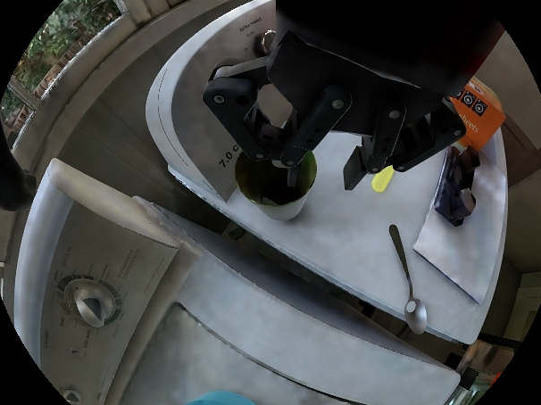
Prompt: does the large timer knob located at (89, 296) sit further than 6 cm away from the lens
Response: yes

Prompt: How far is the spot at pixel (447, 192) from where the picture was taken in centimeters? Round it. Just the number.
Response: 22

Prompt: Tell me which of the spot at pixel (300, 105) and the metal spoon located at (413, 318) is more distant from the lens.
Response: metal spoon located at (413, 318)

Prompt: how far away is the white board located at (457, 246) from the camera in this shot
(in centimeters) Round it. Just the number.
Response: 20

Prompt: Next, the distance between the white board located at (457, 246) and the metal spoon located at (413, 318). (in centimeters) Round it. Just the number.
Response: 13

